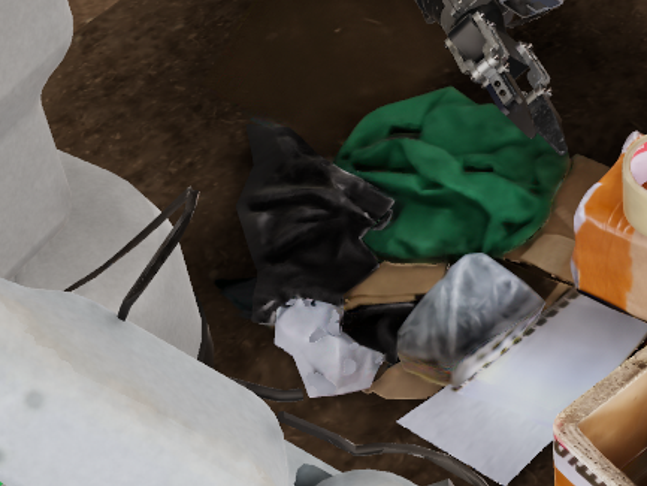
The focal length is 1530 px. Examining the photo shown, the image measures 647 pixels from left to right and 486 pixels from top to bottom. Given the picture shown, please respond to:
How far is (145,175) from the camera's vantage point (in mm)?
2004

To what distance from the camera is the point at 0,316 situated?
0.723m

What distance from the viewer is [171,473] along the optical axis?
0.727m

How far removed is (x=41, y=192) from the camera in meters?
1.276

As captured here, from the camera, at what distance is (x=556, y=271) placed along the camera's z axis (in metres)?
1.749

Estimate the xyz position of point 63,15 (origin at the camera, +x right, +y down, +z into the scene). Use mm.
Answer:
(-203, -177, 1202)

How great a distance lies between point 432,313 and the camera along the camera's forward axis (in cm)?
165.1

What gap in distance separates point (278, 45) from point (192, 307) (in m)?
0.652

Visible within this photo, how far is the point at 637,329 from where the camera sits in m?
1.650

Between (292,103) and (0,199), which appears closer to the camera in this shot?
(0,199)

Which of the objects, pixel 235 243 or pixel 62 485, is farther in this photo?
pixel 235 243

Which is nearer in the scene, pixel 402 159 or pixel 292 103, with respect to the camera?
pixel 402 159

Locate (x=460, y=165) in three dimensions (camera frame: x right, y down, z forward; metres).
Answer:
(0.166, -0.094, 1.845)

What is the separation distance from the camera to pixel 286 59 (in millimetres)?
2142

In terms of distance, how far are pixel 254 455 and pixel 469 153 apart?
1.145 m

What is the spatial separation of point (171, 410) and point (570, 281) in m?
1.059

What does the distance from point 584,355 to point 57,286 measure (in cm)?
56.1
